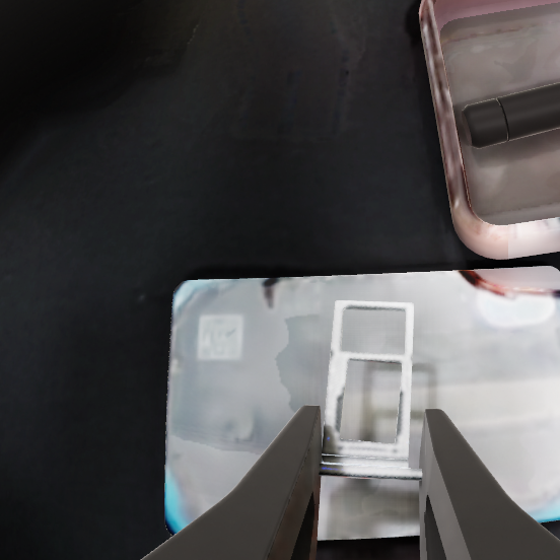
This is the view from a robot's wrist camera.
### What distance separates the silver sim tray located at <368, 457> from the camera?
0.107 meters

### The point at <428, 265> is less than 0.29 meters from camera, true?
yes

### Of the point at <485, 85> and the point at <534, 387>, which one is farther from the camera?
the point at <485, 85>

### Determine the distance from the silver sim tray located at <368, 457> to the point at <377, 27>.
0.121 meters

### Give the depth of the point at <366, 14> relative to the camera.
0.173 meters

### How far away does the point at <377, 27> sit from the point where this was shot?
0.170 meters

